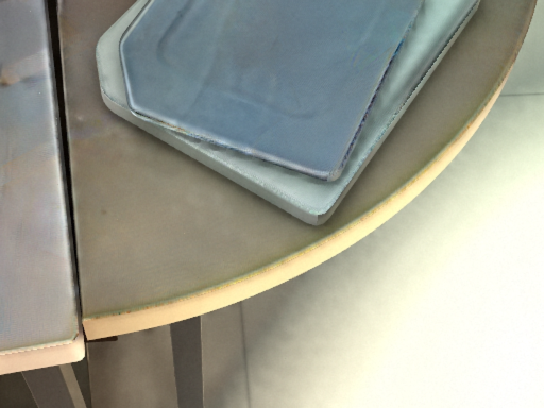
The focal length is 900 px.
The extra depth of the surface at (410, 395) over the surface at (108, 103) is 70.2 centimeters.
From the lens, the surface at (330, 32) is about 89.8 centimeters away.
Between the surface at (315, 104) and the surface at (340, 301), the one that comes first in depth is the surface at (315, 104).
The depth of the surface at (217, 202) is 82.5 centimeters.
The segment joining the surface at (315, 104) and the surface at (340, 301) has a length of 86.0 centimeters.
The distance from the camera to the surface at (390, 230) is 174.4 centimeters.
